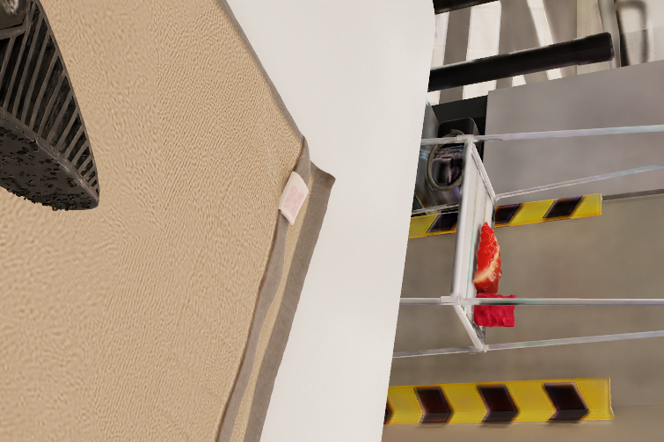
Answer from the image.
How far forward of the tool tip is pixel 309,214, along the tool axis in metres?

Approximately 0.350m.

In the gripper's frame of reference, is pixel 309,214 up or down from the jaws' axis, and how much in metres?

Up by 0.117m.

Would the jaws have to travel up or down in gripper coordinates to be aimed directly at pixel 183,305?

Up.

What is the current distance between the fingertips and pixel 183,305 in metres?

Approximately 0.217m.

